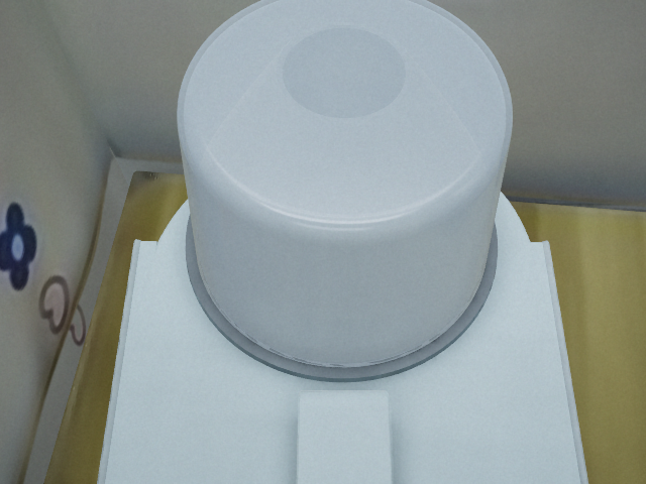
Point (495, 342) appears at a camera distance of 20.8 cm.
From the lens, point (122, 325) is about 21.1 cm away.
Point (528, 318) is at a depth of 21.1 cm.
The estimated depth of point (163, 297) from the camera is 21.5 cm.
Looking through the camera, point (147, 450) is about 19.4 cm away.
